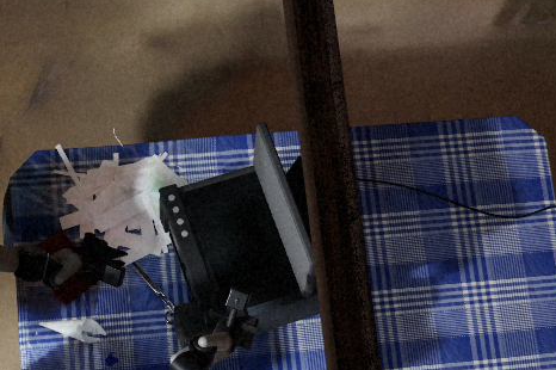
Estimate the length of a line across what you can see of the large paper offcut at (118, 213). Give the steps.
Real size ≈ 13.5 cm
Edge pixels: (95, 226), (148, 198)
Size in the image = √((148 - 95)² + (226 - 198)²) = 60 px
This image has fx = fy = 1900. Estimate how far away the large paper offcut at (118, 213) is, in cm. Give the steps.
Depth = focal length · real size / size in the image = 1900 · 13.5 / 60 = 427.5 cm
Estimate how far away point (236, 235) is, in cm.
419.4
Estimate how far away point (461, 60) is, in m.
5.44
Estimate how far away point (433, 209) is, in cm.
444.8
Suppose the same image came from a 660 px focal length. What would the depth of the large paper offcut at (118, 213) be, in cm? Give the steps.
Depth = focal length · real size / size in the image = 660 · 13.5 / 60 = 148.5 cm
